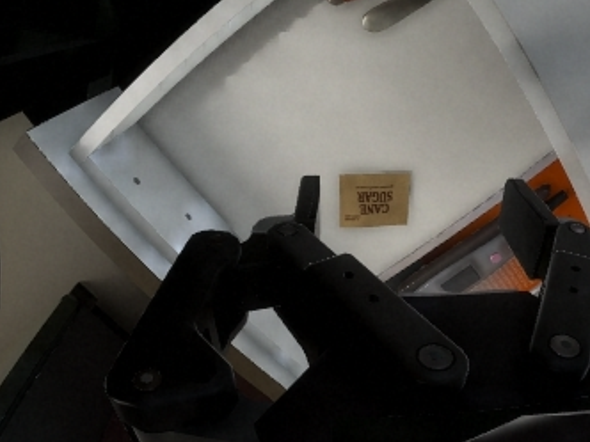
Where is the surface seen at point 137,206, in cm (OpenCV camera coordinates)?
(-11.3, -0.9, 30.6)

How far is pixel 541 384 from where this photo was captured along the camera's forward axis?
0.068 meters

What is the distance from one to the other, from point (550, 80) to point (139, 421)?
0.681ft

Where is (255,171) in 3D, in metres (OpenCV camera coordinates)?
(-0.034, -0.042, 0.375)

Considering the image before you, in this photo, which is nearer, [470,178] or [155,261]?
[155,261]

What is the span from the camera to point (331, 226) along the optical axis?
1.296 ft

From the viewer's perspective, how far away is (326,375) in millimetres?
77

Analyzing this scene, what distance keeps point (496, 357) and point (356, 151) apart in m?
0.297

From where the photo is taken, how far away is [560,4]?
0.159 metres

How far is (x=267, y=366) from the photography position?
1.135ft

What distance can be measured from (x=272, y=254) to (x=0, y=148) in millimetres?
1423

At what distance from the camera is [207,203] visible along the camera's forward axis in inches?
15.45

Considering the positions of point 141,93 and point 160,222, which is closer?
point 141,93

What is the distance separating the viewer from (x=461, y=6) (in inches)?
11.68

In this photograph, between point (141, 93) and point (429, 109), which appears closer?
point (141, 93)

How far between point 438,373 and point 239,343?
0.285 metres

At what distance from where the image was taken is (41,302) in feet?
4.772
